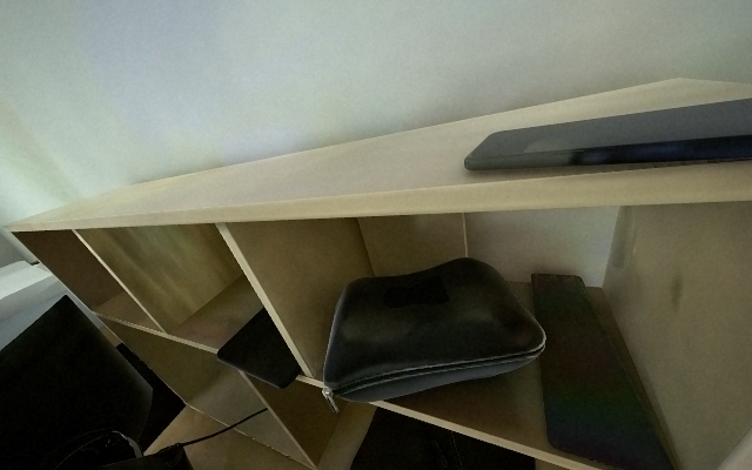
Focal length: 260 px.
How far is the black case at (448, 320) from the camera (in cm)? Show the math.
Real size ~ 21.9 cm
Opposite edges: (326, 351), (522, 302)
Size in pixels = sqrt((522 - 326)**2 + (351 - 302)**2) = 202 px
Depth = focal length * real size / size in pixels = 260 * 21.9 / 202 = 28.2 cm
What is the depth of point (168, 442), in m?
0.856
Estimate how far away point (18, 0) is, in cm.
57.9
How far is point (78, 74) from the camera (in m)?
0.635
